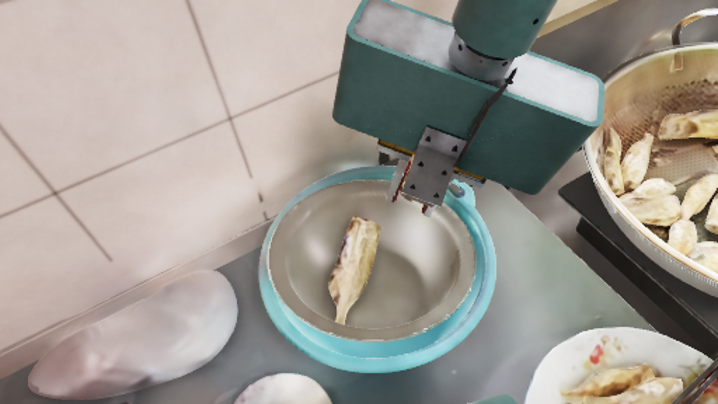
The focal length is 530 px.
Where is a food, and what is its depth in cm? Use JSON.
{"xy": [349, 271], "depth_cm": 52.0}
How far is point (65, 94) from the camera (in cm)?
39.4
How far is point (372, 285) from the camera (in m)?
0.531
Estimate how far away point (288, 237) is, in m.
0.509
